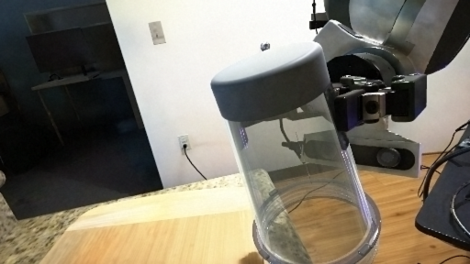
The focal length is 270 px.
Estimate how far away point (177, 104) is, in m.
1.66
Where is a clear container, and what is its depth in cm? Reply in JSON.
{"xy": [278, 163], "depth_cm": 16.2}
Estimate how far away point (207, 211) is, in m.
0.40
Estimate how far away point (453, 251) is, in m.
1.25
